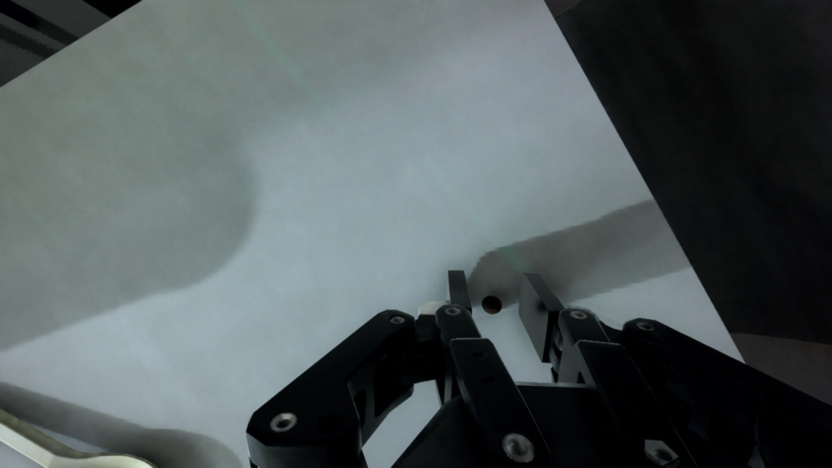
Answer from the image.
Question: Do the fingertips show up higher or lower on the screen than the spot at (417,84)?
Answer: lower

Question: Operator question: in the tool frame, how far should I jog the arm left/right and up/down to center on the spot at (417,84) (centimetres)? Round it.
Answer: left: 3 centimetres; up: 9 centimetres

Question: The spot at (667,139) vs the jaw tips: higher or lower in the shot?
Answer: higher

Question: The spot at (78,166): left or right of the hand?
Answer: left

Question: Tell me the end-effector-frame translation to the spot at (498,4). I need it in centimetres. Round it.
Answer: right: 0 centimetres; up: 13 centimetres; forward: 4 centimetres

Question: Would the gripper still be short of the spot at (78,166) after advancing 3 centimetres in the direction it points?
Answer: no

